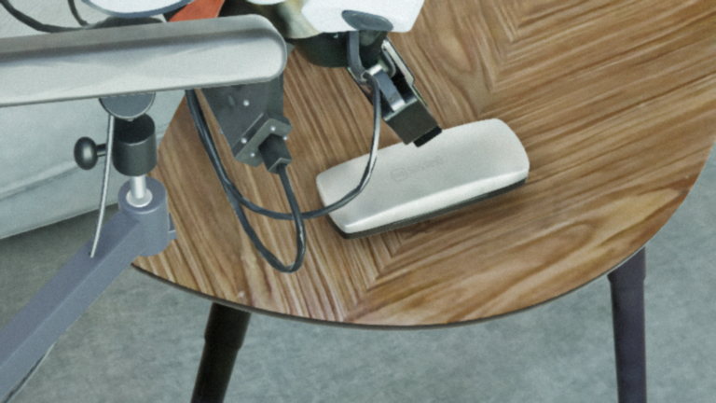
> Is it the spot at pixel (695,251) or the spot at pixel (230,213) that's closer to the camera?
the spot at pixel (230,213)
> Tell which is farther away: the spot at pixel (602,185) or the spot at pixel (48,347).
the spot at pixel (602,185)
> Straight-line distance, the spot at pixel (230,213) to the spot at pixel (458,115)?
about 0.20 m
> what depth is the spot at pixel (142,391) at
about 2.30 m
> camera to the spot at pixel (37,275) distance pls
about 2.38 m
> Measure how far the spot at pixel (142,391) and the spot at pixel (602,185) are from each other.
about 0.62 m
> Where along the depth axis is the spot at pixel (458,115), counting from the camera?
about 1.90 m
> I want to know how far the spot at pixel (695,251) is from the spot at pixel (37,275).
about 0.64 m
